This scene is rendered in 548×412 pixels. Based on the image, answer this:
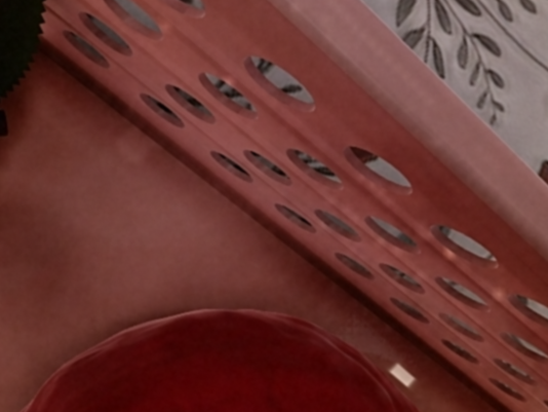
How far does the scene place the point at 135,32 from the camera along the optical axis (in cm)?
9.5

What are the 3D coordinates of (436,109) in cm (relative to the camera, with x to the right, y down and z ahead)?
(1.5, -0.9, 7.1)

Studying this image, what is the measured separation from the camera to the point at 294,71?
74mm

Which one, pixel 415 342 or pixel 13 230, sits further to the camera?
pixel 415 342

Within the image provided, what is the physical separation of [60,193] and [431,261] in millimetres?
69

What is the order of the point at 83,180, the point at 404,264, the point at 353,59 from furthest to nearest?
the point at 83,180
the point at 404,264
the point at 353,59

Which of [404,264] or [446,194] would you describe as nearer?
[446,194]

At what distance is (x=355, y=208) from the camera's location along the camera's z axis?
10.4cm

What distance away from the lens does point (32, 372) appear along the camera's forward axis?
0.14m

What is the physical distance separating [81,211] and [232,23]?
7.5cm

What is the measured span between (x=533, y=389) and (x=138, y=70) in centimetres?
9.0

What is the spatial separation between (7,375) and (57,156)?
40 millimetres

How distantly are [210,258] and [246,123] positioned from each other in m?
0.05

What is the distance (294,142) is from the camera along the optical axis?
9.4 cm

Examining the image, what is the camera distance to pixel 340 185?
0.10m

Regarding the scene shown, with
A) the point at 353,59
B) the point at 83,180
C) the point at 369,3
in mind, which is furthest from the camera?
the point at 369,3

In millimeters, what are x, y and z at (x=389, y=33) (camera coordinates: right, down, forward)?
(10, -15, 68)

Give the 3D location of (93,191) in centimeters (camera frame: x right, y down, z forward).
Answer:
(-3.3, -0.3, 13.9)

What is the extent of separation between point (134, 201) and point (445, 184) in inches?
3.06

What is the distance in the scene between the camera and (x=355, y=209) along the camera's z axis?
4.10 inches

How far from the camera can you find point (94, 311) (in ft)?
0.46

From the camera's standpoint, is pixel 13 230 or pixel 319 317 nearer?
pixel 13 230

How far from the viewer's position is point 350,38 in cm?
6.7
